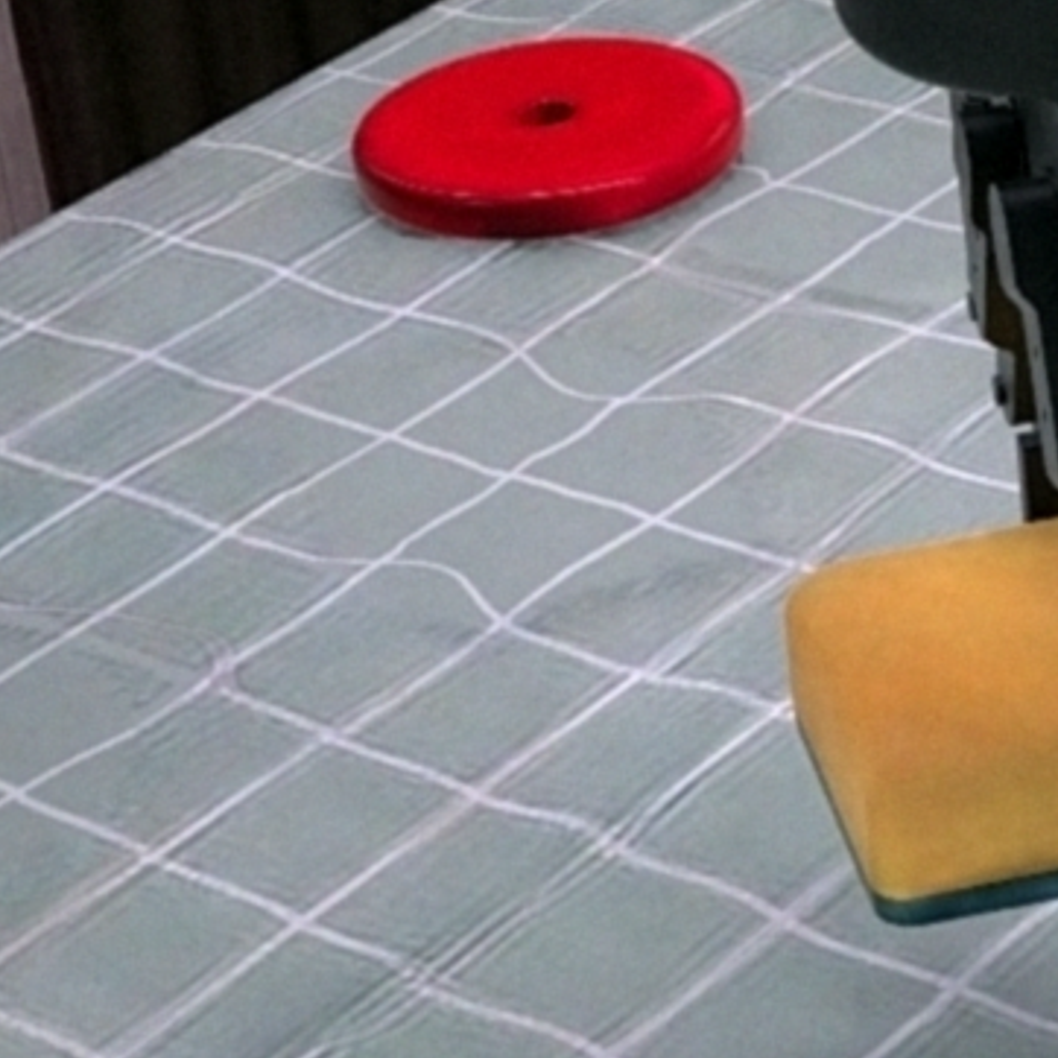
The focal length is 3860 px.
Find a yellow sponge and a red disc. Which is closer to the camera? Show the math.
Yellow sponge: at (960, 767), depth ≈ 56.3 cm
Red disc: at (629, 106), depth ≈ 95.6 cm
Comparison: 56.3 < 95.6
Closer: yellow sponge
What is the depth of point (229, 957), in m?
0.692
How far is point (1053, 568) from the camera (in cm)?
60.1
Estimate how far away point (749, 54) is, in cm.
100.7
